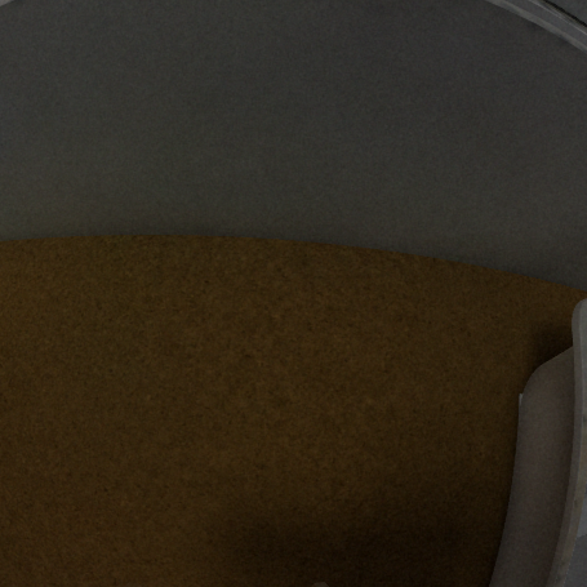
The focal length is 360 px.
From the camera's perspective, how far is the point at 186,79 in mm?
150

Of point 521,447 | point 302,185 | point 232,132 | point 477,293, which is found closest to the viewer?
point 232,132

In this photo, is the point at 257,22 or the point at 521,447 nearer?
the point at 257,22

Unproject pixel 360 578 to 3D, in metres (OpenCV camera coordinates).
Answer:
(0.066, 0.221, 0.222)

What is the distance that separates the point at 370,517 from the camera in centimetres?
24.0

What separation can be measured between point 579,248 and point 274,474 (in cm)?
32.8

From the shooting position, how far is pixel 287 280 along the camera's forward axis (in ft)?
0.973

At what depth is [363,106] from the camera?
0.167m

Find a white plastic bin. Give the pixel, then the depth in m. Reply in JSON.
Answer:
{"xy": [568, 541], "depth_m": 0.151}

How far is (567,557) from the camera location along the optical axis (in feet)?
0.483

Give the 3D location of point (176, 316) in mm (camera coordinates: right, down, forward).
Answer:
(-94, 18, 278)

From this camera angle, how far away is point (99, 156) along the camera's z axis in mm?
198

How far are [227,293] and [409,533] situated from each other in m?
0.249

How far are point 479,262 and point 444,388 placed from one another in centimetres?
12.4

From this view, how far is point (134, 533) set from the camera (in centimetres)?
21.6

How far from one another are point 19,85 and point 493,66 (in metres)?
0.230

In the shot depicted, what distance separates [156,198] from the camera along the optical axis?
24.8 cm

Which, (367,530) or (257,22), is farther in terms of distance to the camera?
(367,530)
